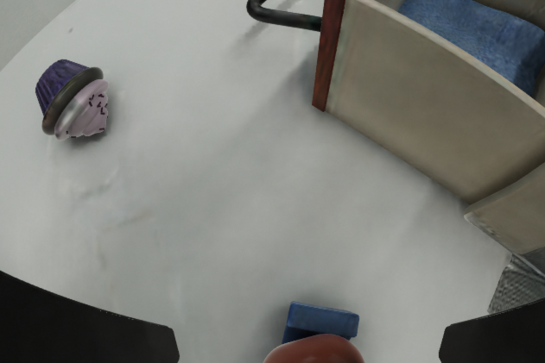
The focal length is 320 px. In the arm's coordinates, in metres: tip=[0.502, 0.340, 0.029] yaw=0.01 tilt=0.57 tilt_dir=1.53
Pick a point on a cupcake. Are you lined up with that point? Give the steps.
Cupcake: at (63, 93)
Where the gripper would land: (303, 329)
Error right in the picture ≈ -0.133 m
Error up in the picture ≈ 0.105 m
Picture right, in the arm's axes = (cos(yaw), sin(yaw)) = (cos(0.01), sin(0.01)) = (1.000, 0.010)
Picture up, in the arm's axes = (-sin(yaw), cos(yaw)) = (-0.010, 1.000)
Move = error right × picture right + error up × picture up = -0.133 × (1.000, 0.010) + 0.105 × (-0.010, 1.000) = (-0.134, 0.104) m
New position = tip + move = (0.502, 0.340) + (-0.134, 0.104) = (0.368, 0.444) m
Distance to move = √((-0.134)² + 0.104²) = 0.170 m
Lined up (within 0.02 m)? 0.170 ≥ 0.02, so no
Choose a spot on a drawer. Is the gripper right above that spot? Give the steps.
Drawer: at (483, 131)
Where the gripper would land: (303, 329)
Error right in the picture ≈ 0.077 m
Error up in the picture ≈ 0.078 m
Picture right, in the arm's axes = (cos(yaw), sin(yaw)) = (cos(0.01), sin(0.01)) = (1.000, 0.010)
Picture up, in the arm's axes = (-sin(yaw), cos(yaw)) = (-0.010, 1.000)
Move = error right × picture right + error up × picture up = 0.077 × (1.000, 0.010) + 0.078 × (-0.010, 1.000) = (0.076, 0.079) m
New position = tip + move = (0.502, 0.340) + (0.076, 0.079) = (0.578, 0.419) m
Distance to move = √(0.076² + 0.079²) = 0.110 m
Lined up (within 0.02 m)? 0.110 ≥ 0.02, so no
